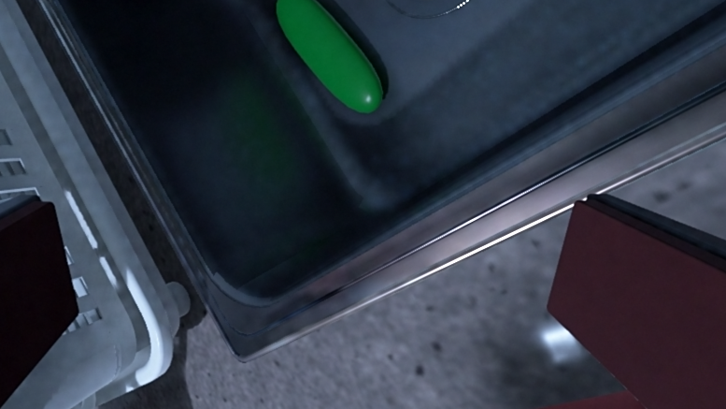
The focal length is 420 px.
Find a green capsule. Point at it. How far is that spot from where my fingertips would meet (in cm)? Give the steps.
Where the fingertips would meet: pixel (316, 258), depth ≈ 7.8 cm
Green capsule: pixel (348, 73), depth ≈ 38.2 cm
Ahead = object depth - fingertip depth = 38.2 - 7.8 = 30.4 cm
Right of the fingertips ≈ 4.0 cm
Down from the fingertips ≈ -15.0 cm
Total distance = sqrt(ahead^2 + right^2 + down^2) = sqrt(30.4^2 + 4.0^2 + (-15.0)^2) = 34.1 cm
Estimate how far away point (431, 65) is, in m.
0.372
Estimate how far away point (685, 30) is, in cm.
26.5
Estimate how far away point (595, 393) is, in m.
0.166
